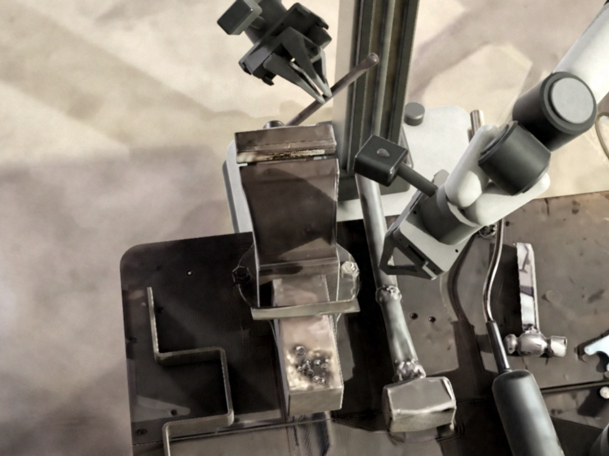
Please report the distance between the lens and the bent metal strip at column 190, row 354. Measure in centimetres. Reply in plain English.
Close to 148 centimetres.

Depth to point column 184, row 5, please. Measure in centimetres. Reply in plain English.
Depth: 288 centimetres.

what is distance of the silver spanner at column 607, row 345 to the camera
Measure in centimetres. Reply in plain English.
It's roughly 152 centimetres from the lens.

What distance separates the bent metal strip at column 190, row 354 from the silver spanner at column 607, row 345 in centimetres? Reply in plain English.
48 centimetres or so.

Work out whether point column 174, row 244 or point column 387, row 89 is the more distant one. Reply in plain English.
Point column 387, row 89, I'd say.

